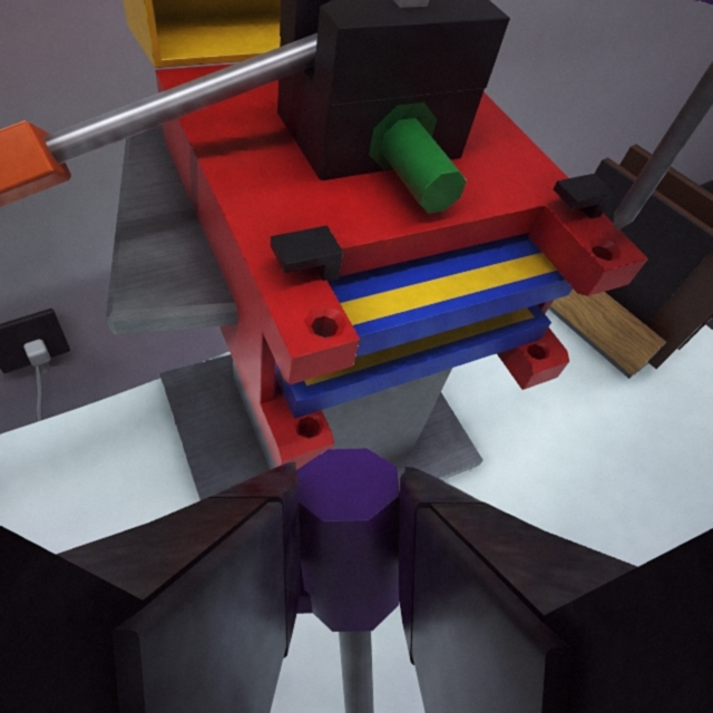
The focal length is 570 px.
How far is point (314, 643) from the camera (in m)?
0.31
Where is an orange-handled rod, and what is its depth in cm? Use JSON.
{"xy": [35, 166], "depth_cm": 16.5}
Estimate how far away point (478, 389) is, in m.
0.43
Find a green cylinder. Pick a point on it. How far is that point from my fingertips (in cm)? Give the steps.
Where the fingertips would meet: pixel (348, 501), depth: about 9.9 cm
Green cylinder: pixel (408, 162), depth: about 18.5 cm
Forward = object depth - fingertip depth = 18.5 - 9.9 = 8.6 cm
Right of the fingertips: about 1.8 cm
Down from the fingertips: about -8.8 cm
Total distance = sqrt(forward^2 + right^2 + down^2) = sqrt(8.6^2 + 1.8^2 + (-8.8)^2) = 12.4 cm
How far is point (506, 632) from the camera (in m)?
0.04
